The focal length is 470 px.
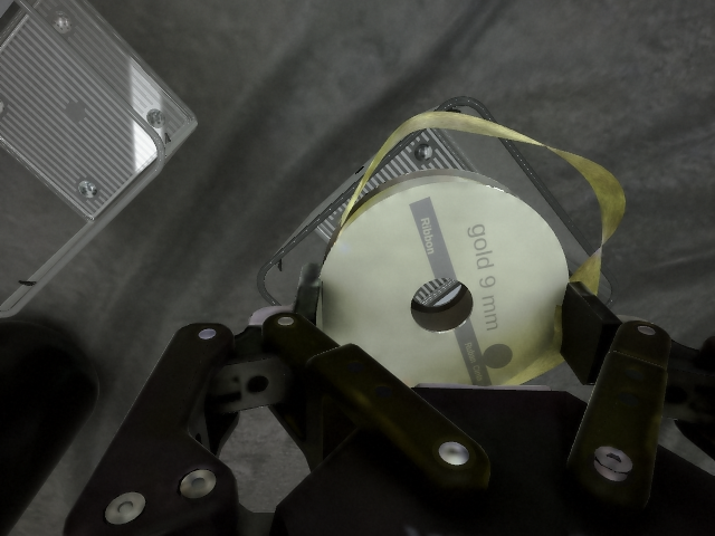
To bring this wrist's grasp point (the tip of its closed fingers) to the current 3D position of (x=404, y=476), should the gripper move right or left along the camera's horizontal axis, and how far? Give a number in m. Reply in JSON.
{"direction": "left", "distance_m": 0.020}

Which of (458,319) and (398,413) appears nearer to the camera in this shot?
(398,413)

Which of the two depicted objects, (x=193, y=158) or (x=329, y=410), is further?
(x=193, y=158)

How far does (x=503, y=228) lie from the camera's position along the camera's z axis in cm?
14.1

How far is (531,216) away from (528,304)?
0.099 ft

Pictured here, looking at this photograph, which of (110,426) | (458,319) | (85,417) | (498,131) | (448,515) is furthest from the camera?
(110,426)

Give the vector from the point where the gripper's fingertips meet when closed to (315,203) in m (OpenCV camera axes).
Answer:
(-0.049, -0.037, 0.064)

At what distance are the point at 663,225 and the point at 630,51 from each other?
8.8cm

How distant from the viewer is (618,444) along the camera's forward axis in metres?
0.08

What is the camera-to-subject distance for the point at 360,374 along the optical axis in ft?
0.30

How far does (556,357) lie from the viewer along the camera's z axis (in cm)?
15.3

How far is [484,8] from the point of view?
201mm

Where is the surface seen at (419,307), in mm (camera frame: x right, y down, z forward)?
(23, 15, 173)

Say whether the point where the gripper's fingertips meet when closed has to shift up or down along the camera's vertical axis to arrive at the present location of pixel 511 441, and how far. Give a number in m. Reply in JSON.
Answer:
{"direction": "down", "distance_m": 0.028}

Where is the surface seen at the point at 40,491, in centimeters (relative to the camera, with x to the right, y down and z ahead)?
(-21.6, 15.3, 31.7)

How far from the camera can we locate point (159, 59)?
210mm

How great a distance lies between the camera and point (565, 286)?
0.15 m

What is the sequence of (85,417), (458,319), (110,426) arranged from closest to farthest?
1. (458,319)
2. (85,417)
3. (110,426)

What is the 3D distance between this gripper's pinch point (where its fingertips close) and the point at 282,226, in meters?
0.10

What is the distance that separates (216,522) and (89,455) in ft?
0.95

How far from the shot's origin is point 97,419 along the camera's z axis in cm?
29.4

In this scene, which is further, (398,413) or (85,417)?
(85,417)

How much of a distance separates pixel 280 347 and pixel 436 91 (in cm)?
15.3

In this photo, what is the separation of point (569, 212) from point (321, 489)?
206mm

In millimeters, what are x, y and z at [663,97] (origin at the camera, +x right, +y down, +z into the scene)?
(142, -79, 217)

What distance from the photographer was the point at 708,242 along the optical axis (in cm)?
24.2

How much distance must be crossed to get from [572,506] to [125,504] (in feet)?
0.22
